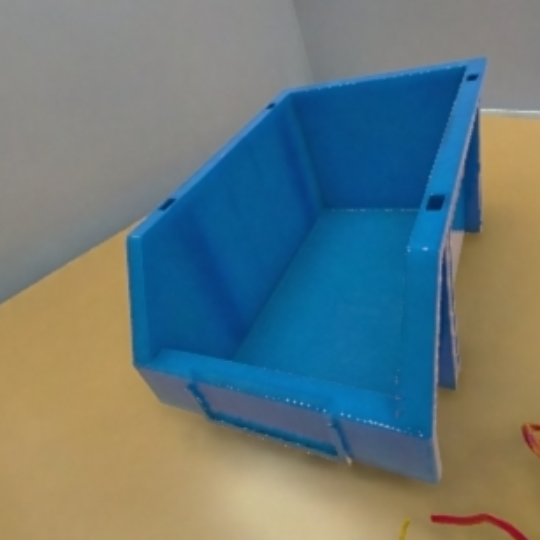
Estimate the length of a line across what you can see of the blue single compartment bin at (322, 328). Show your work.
Actual size ≈ 15.4 cm
Edge pixels: (140, 222), (457, 270)
Size in the image = √((457 - 140)² + (270 - 222)²) = 321 px
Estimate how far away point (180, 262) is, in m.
0.235
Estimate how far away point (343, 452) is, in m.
0.178
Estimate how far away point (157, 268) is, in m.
0.220
